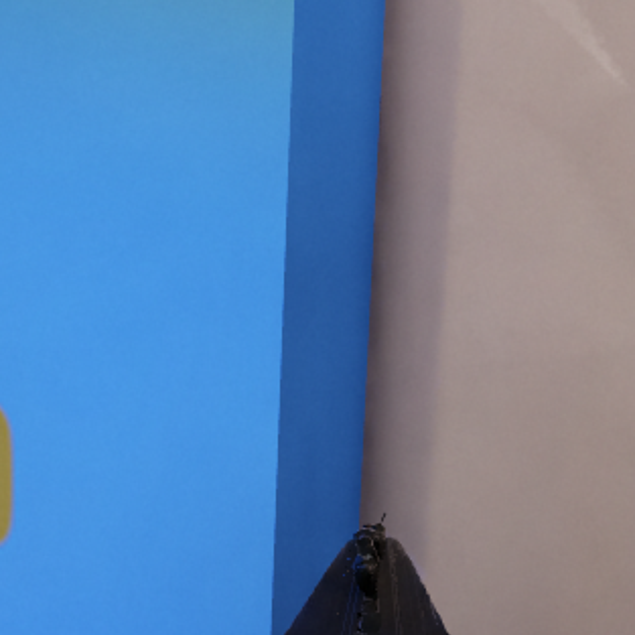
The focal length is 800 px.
Measured in the wrist cam image, the point at 307,69's vertical distance from the end effector's aim line is 51 mm up.
The sideways correction needed to align the end effector with the point at 295,530 is 15 mm to the left.
Measured left/right from the fingertips, the point at 404,516 sits 4 mm to the right.
